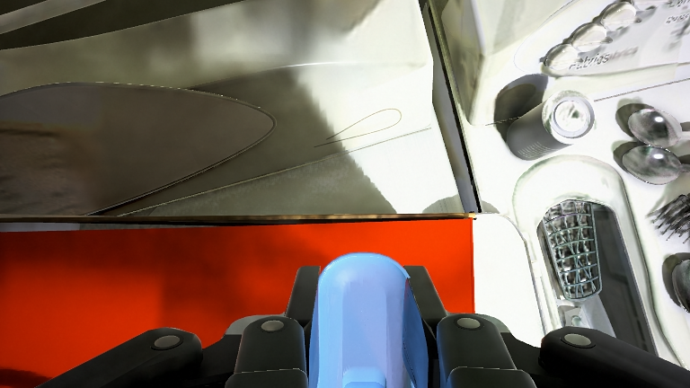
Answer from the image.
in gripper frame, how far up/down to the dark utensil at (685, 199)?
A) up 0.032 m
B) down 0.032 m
B)
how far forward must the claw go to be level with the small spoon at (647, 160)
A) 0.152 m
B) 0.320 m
B)
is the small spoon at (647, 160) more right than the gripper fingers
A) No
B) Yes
B)
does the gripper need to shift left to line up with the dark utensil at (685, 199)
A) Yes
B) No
B)
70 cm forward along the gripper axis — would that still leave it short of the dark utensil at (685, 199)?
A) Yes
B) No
B)
